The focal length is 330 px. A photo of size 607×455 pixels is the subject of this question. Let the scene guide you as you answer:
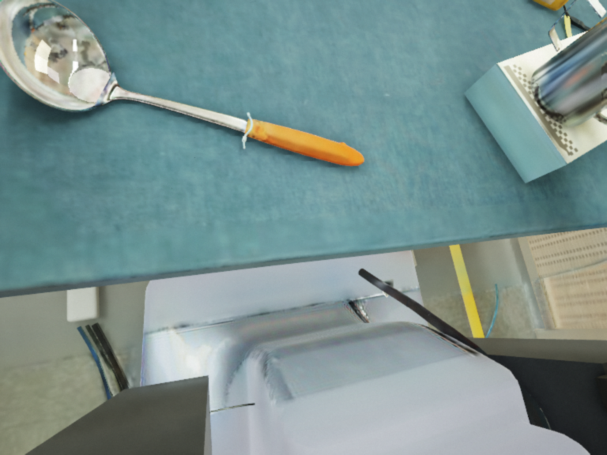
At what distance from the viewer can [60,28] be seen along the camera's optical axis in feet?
0.799

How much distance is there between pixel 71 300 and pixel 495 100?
3.329ft

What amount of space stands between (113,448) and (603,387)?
16.48 inches

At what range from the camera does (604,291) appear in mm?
1026

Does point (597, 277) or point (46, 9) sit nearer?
point (46, 9)

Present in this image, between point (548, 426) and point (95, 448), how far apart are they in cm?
40.8

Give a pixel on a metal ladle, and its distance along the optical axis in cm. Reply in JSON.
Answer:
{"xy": [29, 50], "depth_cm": 23.4}

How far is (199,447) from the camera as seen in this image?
0.228m

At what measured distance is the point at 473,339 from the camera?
62.1cm

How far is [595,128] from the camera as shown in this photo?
336 mm

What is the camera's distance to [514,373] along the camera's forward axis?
403 millimetres

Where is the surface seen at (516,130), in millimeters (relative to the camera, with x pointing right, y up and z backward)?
(217, 99, -337)

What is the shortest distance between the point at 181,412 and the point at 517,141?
44.4 cm

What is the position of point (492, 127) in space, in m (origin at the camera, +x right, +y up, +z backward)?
(0.205, 0.108, -0.357)

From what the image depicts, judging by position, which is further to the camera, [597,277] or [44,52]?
[597,277]

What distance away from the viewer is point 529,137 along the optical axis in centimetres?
32.9

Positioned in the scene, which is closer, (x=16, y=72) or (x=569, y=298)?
(x=16, y=72)

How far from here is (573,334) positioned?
1.116m
